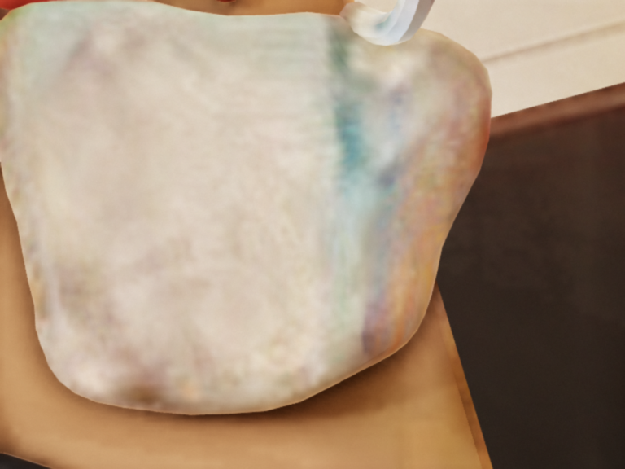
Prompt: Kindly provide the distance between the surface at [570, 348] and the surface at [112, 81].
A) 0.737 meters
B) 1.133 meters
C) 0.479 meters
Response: C

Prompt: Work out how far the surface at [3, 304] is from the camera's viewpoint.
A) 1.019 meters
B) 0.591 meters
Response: B

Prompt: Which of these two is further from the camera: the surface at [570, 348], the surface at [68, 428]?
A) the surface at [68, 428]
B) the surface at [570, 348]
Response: B

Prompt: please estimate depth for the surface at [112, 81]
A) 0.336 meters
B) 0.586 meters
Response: B

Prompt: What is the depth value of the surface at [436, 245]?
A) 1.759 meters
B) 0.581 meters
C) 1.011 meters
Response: B

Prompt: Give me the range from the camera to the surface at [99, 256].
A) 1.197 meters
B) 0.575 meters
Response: B

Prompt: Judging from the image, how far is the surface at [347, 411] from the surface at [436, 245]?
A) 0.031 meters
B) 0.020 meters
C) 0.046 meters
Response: C

